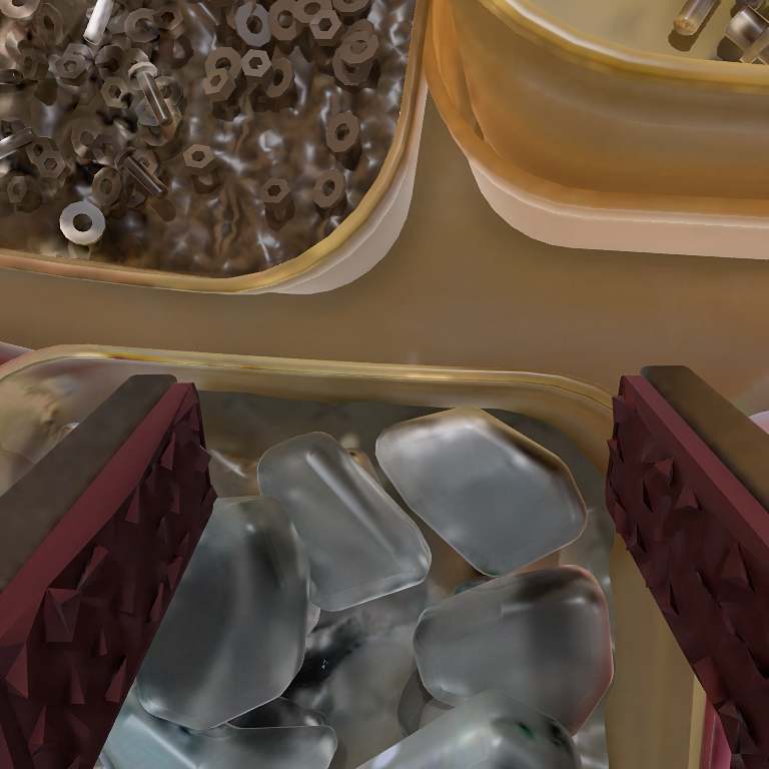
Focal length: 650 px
Give me the longest visible dimension of the clear grey chunk at [443, 476]. (Unit: cm)
4
